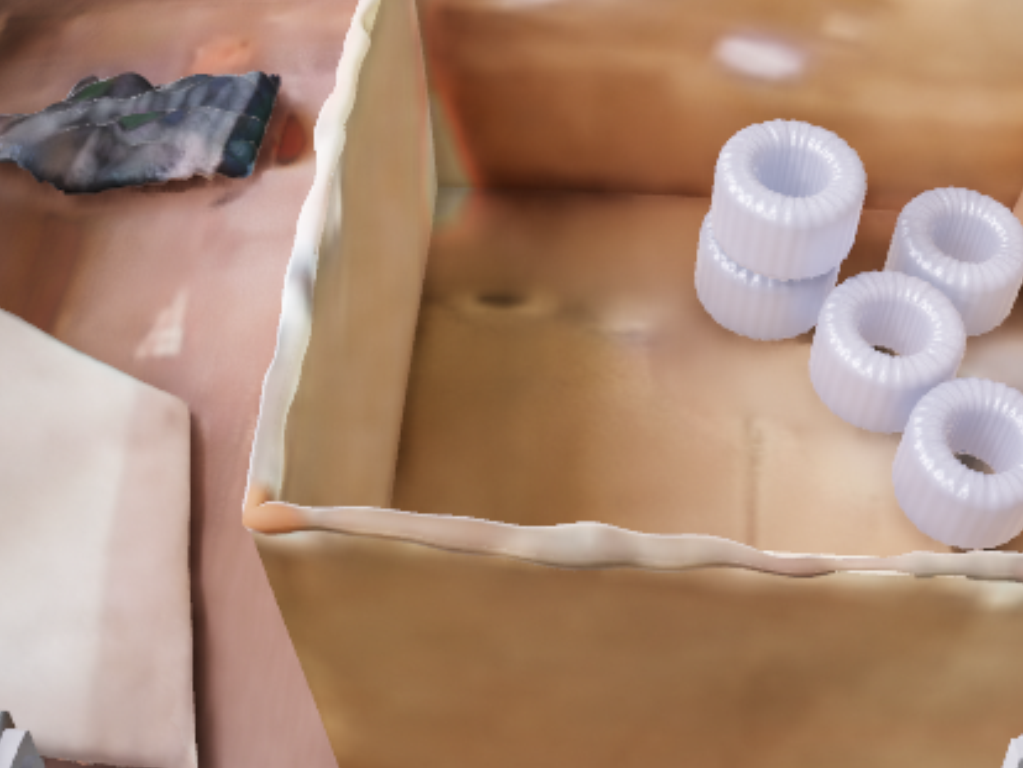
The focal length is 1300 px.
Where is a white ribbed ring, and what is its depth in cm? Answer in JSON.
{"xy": [816, 186], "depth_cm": 56.3}
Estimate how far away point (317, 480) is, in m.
0.39
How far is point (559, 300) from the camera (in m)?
0.60
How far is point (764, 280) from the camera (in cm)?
56.0
